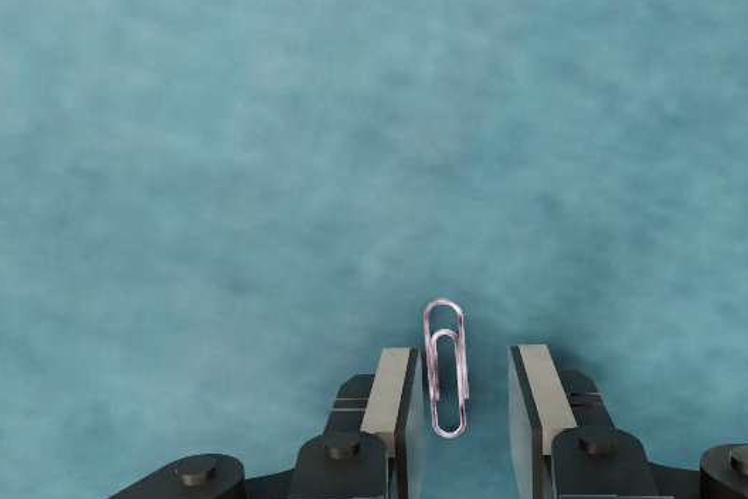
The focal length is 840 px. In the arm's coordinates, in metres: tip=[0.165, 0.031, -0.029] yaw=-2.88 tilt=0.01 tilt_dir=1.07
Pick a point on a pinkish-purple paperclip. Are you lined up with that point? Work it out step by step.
Pinkish-purple paperclip: pixel (452, 304)
Where the gripper would land: (465, 383)
Offset right in the picture ~ -0.002 m
Offset up in the picture ~ 0.016 m
Picture right, in the arm's axes = (cos(yaw), sin(yaw)) = (cos(-2.88), sin(-2.88)) = (-0.966, -0.259)
Picture up, in the arm's axes = (-sin(yaw), cos(yaw)) = (0.259, -0.966)
Move = offset right * picture right + offset up * picture up = -0.002 * (-0.966, -0.259) + 0.016 * (0.259, -0.966) = (0.006, -0.015) m
Goal = tip + move = (0.165, 0.031) + (0.006, -0.015) = (0.171, 0.016) m
Length of the move = sqrt(0.006**2 + (-0.015)**2) = 0.016 m
Lined up (within 0.02 m)? 0.016 < 0.02, so yes
